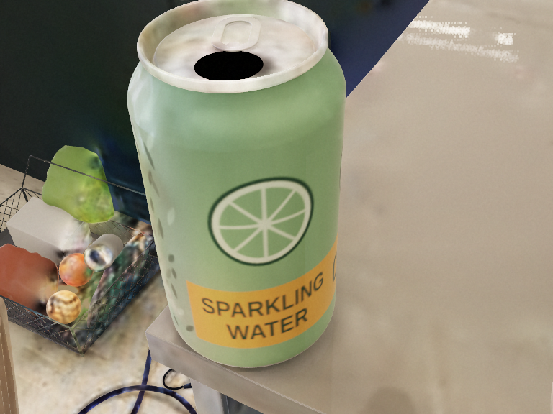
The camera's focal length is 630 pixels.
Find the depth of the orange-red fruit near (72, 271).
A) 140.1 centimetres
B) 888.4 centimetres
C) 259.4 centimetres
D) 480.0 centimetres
A)

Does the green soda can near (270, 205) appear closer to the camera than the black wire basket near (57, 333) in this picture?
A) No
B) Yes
B)

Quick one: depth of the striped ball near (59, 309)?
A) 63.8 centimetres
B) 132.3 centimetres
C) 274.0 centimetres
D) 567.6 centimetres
B)

